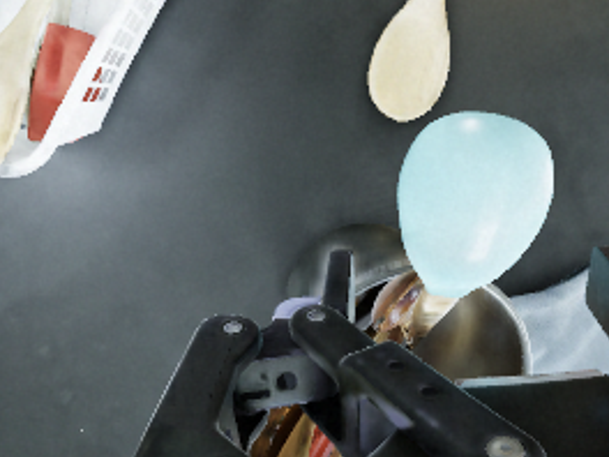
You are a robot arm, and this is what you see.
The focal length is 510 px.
<question>Relative to the camera, is the wooden spoon seen at (416, 75) farther off than the blue spoon seen at (464, 183)?
A) No
B) Yes</question>
<answer>B</answer>
<question>Relative to the camera, is the spot at pixel (506, 174) farther off than the spot at pixel (354, 144)?
A) Yes
B) No</question>
<answer>B</answer>
<question>Relative to the camera, is the spot at pixel (326, 384) farther off than the spot at pixel (464, 213)?
A) Yes
B) No</question>
<answer>B</answer>
<question>Along the viewing direction, how far away is the spot at pixel (607, 169)?
A) 1.8 inches
B) 16.7 inches
C) 8.0 inches
D) 3.8 inches</question>
<answer>B</answer>
<question>Checking: how far is the spot at pixel (367, 111) from my camera right now?
A) 3.5 inches
B) 15.6 inches
C) 7.4 inches
D) 33.2 inches</question>
<answer>B</answer>
<question>What's the depth to the spot at pixel (559, 275)?
A) 59.5 inches
B) 32.1 inches
C) 17.4 inches</question>
<answer>C</answer>
<question>need distance the wooden spoon seen at (416, 75) to the spot at pixel (607, 169)
A) 5.2 inches
B) 8.4 inches</question>
<answer>B</answer>
